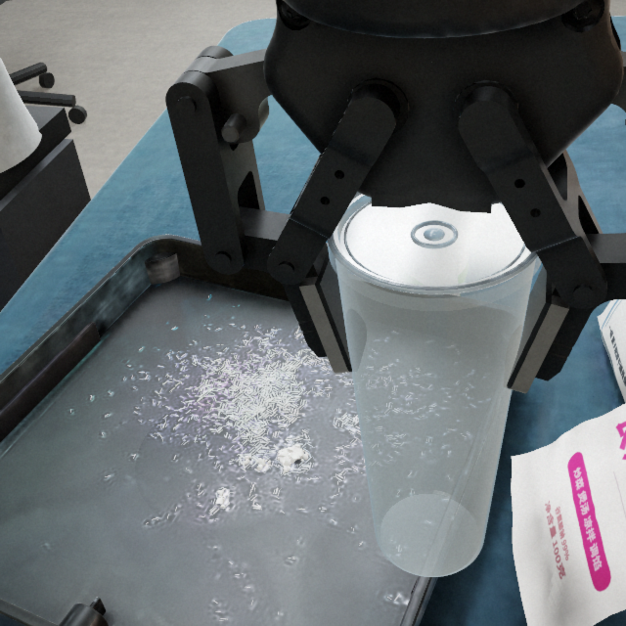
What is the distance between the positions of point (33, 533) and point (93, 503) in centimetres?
3.3

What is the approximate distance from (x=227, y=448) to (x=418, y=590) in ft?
0.505

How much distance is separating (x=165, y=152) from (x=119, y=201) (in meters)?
0.090

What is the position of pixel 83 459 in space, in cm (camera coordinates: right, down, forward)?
(-13.0, 8.3, 45.9)

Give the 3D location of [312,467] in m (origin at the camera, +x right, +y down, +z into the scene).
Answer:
(0.000, 0.084, 0.441)

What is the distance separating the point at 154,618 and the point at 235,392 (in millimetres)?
151

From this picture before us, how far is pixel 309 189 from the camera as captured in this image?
20.7cm

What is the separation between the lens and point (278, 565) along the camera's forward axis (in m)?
0.395

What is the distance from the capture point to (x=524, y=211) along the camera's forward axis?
196 mm

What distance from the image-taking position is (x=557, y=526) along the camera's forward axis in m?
0.347

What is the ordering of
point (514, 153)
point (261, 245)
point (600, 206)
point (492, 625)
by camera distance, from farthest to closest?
point (600, 206)
point (492, 625)
point (261, 245)
point (514, 153)

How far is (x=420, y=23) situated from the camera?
15.3cm

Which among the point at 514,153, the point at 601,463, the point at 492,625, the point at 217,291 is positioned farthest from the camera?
the point at 217,291

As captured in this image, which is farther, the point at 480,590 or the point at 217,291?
the point at 217,291

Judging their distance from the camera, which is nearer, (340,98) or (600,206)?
(340,98)

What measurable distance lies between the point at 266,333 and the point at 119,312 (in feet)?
0.348

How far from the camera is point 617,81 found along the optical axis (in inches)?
7.07

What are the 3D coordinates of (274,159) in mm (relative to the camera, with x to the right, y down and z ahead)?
(-35, -138, 726)

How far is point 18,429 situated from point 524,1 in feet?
1.352

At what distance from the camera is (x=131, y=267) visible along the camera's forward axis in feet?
1.833

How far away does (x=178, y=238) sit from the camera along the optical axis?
570mm

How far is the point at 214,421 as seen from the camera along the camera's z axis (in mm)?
475

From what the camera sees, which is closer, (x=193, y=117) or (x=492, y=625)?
(x=193, y=117)
